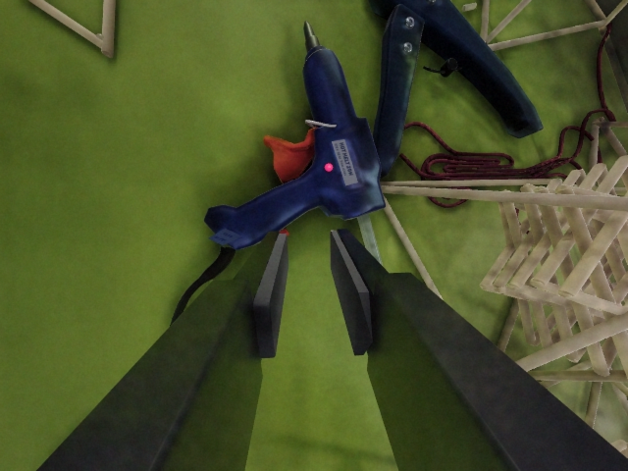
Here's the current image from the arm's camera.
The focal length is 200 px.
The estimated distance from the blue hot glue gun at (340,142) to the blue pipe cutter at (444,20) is 0.14 m.
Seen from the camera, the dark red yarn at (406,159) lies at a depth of 0.15 m.
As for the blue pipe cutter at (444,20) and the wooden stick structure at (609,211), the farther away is the blue pipe cutter.
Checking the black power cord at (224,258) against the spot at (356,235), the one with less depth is the black power cord at (224,258).
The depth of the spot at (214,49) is 0.13 m.
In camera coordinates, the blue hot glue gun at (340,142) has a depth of 0.12 m.
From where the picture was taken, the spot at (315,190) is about 0.12 m away.
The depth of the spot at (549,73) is 0.20 m.
